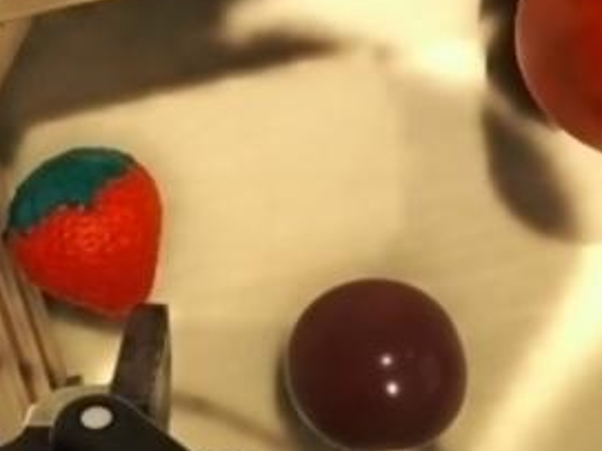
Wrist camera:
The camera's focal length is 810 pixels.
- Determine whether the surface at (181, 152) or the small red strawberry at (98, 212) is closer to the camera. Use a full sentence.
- The nearer to the camera, of the surface at (181, 152) and the small red strawberry at (98, 212), is the small red strawberry at (98, 212).
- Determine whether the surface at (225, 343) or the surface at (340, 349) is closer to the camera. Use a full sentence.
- The nearer to the camera, of the surface at (225, 343) and the surface at (340, 349), is the surface at (340, 349).
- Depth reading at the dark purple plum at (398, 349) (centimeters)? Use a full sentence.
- The dark purple plum at (398, 349) lies at roughly 23.0 cm from the camera.
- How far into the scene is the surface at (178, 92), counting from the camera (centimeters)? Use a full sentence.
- From where the picture was taken, the surface at (178, 92) is about 24.1 cm away.
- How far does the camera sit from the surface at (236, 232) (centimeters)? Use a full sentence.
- The surface at (236, 232) appears at a camera distance of 26.0 cm.
